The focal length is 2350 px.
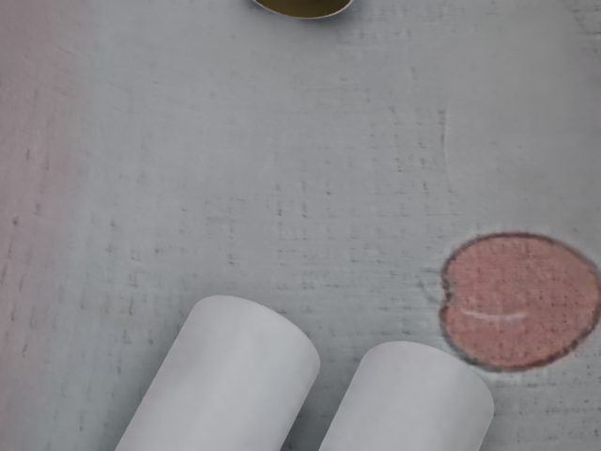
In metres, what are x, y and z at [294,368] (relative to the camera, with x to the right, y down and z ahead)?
(-0.002, 0.043, 0.708)

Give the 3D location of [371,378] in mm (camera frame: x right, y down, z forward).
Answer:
(21, 46, 706)

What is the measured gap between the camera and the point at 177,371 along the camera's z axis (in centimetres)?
70.1

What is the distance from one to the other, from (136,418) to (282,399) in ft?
0.144

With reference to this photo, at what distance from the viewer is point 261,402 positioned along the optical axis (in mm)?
697

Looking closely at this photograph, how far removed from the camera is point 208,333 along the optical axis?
0.706 meters

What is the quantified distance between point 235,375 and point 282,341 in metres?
0.020

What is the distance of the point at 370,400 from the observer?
2.293 ft

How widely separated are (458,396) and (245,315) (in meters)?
0.068

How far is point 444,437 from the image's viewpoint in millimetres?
694

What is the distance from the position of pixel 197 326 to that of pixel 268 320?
0.071ft

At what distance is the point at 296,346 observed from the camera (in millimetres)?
710

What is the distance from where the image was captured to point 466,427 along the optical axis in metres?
0.701

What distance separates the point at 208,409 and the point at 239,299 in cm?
3.9

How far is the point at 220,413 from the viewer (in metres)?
0.690

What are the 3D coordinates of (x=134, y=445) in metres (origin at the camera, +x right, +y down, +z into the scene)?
(-0.048, 0.064, 0.687)

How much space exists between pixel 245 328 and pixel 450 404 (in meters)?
0.065

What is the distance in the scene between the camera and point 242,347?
0.702 m
